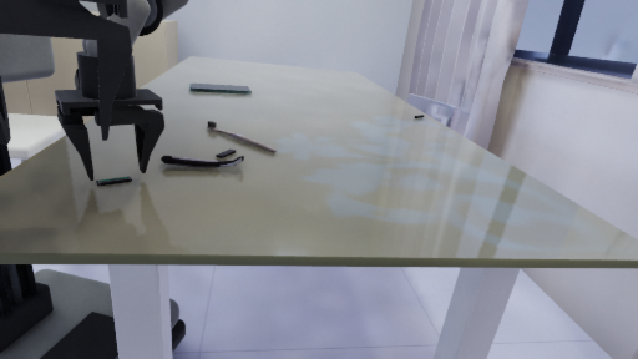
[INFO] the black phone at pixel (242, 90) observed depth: 1.093 m.
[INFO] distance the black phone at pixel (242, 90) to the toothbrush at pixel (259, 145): 0.486 m.
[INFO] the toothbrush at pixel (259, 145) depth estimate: 0.664 m.
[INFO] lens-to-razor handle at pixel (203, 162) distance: 0.552 m.
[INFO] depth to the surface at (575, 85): 1.544 m.
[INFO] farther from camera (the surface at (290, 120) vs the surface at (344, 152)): The surface at (290, 120).
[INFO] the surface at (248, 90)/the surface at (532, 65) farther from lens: The surface at (532, 65).
